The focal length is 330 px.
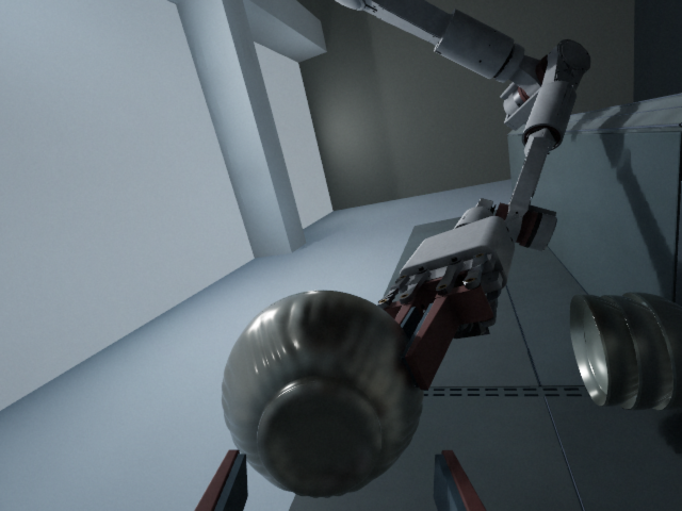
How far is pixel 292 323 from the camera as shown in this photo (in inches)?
6.48

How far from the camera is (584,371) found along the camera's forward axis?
39.0 centimetres

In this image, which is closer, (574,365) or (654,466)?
(654,466)

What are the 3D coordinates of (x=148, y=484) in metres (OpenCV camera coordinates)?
(-0.333, 0.398, 0.566)

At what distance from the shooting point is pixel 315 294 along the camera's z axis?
0.182 metres

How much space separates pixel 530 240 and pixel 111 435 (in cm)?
90.1

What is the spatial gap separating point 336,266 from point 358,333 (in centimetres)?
137.9

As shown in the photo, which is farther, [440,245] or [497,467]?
[497,467]

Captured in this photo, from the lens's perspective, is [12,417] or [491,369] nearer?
[491,369]

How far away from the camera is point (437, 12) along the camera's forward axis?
1.772 ft

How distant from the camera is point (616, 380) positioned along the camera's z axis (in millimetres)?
302

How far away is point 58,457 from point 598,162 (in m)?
1.167

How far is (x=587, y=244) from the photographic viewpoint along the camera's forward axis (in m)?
0.606

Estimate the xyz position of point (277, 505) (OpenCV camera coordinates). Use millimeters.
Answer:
(-93, 365, 478)

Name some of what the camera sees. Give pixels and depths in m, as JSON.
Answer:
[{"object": "steel bowl", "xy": [647, 363], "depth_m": 0.292}]

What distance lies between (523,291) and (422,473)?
0.489 meters

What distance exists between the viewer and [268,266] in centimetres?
183.2

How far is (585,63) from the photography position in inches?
20.80
